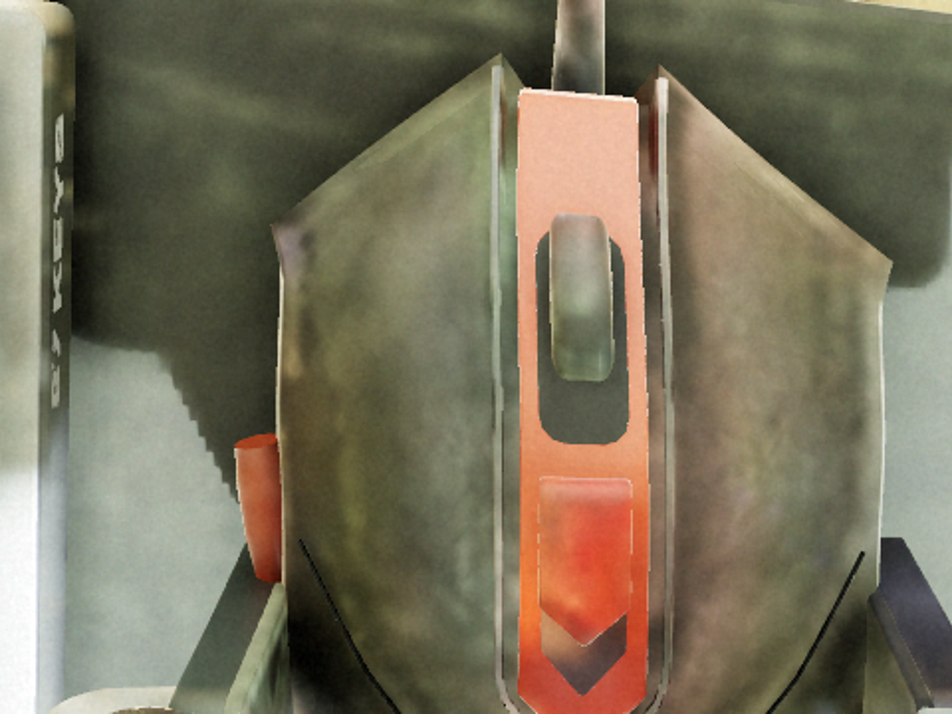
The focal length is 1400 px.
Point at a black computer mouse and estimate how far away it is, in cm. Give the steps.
Position in the image: (522, 348)
Edge pixels: (277, 357), (882, 357)
Span in pixels = 882 − 277 = 605 px
True span ≈ 6.2 cm
Depth = focal length × true span / span in pixels = 1400 × 6.2 / 605 = 14.3 cm
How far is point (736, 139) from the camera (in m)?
0.140
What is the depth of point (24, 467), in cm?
15.9
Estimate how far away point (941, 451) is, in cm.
17.7
